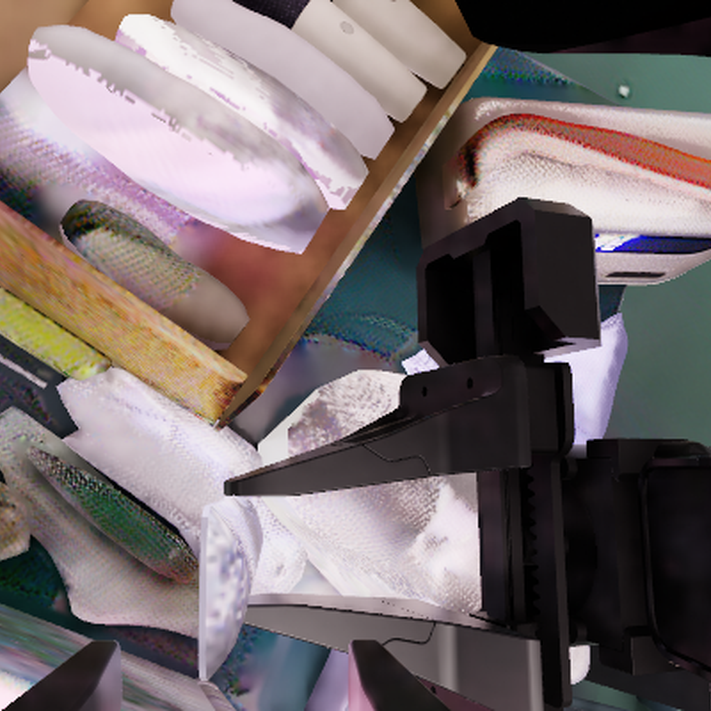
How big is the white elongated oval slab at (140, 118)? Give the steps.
Real span ≈ 15.0 cm
Edge pixels: (28, 52), (319, 226)
Apparent span = √((319 - 28)² + (226 - 52)²) = 339 px
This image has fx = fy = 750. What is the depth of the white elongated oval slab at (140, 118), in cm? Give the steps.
Depth = focal length × real span / apparent span = 750 × 15.0 / 339 = 33.2 cm
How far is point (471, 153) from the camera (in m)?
0.36
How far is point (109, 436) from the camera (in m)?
0.35
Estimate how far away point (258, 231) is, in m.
0.36
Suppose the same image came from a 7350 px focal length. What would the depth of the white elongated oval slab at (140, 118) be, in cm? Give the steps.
Depth = focal length × real span / apparent span = 7350 × 15.0 / 339 = 325.2 cm
